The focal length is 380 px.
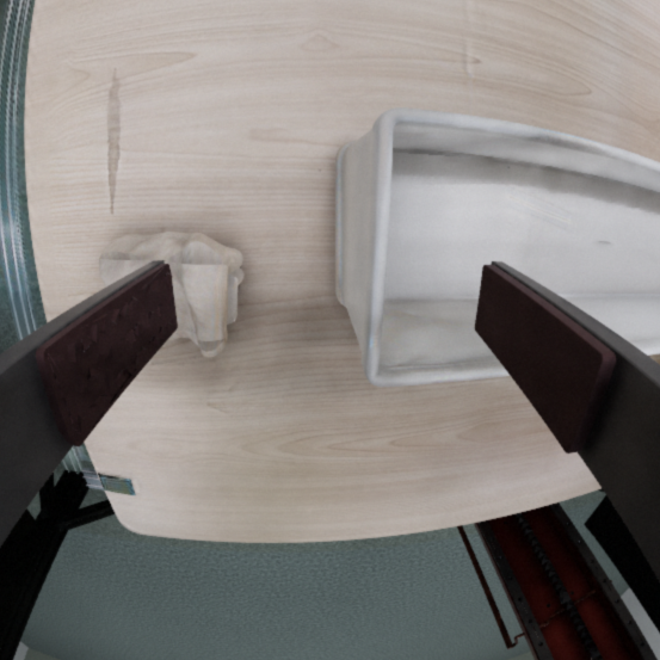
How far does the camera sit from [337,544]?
1.32 metres

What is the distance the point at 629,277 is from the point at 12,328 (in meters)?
1.35

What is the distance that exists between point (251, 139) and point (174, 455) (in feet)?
0.80

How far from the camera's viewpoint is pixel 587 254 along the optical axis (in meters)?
0.23

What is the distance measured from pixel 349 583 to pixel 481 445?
5.108 ft

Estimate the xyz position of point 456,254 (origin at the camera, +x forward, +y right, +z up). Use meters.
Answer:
(0.220, 0.077, 0.046)

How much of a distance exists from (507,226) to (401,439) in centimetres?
18.0

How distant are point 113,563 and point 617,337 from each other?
1969 mm

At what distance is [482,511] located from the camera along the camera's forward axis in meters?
0.35

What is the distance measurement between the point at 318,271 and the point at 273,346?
0.06 m

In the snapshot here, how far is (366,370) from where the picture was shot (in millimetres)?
147

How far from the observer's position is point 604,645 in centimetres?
29.0

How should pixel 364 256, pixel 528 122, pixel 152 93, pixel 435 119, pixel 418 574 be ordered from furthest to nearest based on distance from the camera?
1. pixel 418 574
2. pixel 528 122
3. pixel 152 93
4. pixel 364 256
5. pixel 435 119

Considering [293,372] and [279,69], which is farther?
[293,372]

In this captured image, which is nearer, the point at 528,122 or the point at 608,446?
the point at 608,446

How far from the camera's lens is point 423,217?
0.20 metres

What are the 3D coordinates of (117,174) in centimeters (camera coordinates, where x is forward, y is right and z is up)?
(19.5, -13.1, 9.5)

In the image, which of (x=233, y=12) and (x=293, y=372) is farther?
(x=293, y=372)

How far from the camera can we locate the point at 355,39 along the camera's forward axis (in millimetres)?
178

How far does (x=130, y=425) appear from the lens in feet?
0.87

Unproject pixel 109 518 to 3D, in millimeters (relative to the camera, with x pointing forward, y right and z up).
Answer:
(1191, -860, -748)

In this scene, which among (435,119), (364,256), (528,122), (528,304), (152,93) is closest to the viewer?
(528,304)

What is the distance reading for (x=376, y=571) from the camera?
4.713ft
